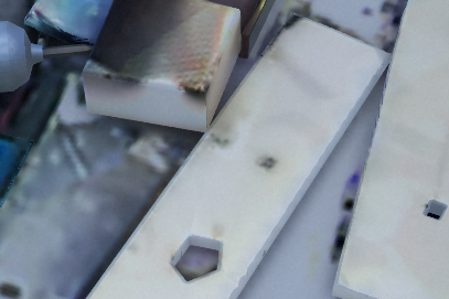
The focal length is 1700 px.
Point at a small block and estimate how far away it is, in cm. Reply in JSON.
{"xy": [126, 74], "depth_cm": 91.5}
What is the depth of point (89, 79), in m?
0.922
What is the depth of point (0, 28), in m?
0.926
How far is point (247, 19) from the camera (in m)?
0.980
